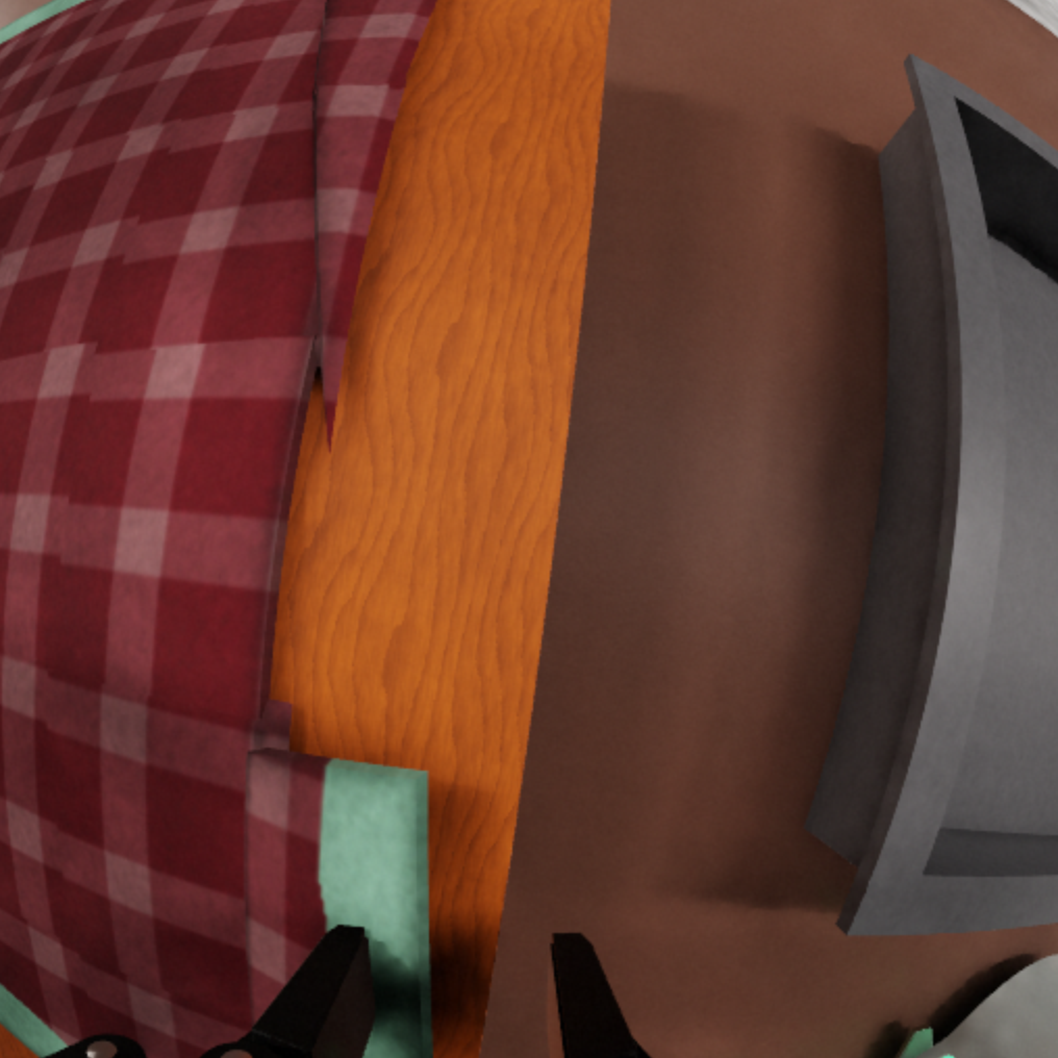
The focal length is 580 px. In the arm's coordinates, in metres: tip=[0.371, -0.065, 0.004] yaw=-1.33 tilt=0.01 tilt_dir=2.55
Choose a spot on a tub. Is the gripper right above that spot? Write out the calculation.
Tub: pixel (977, 715)
Spot straight below the gripper: (464, 939)
Error right in the image ≈ 0.222 m
Error up in the image ≈ 0.022 m
Image right, in the arm's axes = (cos(yaw), sin(yaw)) = (cos(-1.33), sin(-1.33)) = (0.238, -0.971)
Image up, in the arm's axes = (-sin(yaw), cos(yaw)) = (0.971, 0.238)
Move = error right × image right + error up × image up = 0.222 × (0.238, -0.971) + 0.022 × (0.971, 0.238) = (0.074, -0.210) m
Target = tip + move = (0.371, -0.065) + (0.074, -0.210) = (0.445, -0.275) m
Distance to move = √(0.074² + (-0.210)²) = 0.223 m
Lined up (within 0.02 m)? 0.223 ≥ 0.02, so no
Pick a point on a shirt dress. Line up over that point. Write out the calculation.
Shirt dress: pixel (73, 375)
Spot straight below the gripper: (464, 939)
Error right in the image ≈ -0.099 m
Error up in the image ≈ 0.129 m
Image right, in the arm's axes = (cos(yaw), sin(yaw)) = (cos(-1.33), sin(-1.33)) = (0.238, -0.971)
Image up, in the arm's axes = (-sin(yaw), cos(yaw)) = (0.971, 0.238)
Move = error right × image right + error up × image up = -0.099 × (0.238, -0.971) + 0.129 × (0.971, 0.238) = (0.102, 0.127) m
Target = tip + move = (0.371, -0.065) + (0.102, 0.127) = (0.473, 0.062) m
Distance to move = √(0.102² + 0.127²) = 0.163 m
Lined up already (within 0.02 m)? 0.163 ≥ 0.02, so no
